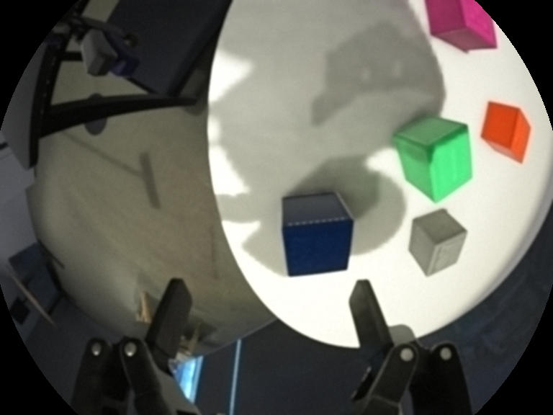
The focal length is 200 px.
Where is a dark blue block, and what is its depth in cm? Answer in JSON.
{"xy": [325, 238], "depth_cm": 13.9}
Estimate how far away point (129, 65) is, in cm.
12.3
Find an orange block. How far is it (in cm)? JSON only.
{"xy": [486, 136], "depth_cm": 12.6}
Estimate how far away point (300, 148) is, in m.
0.159
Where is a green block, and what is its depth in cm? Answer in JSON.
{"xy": [440, 149], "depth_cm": 10.3}
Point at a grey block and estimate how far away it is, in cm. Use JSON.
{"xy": [439, 239], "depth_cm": 15.1}
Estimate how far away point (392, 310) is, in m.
0.295
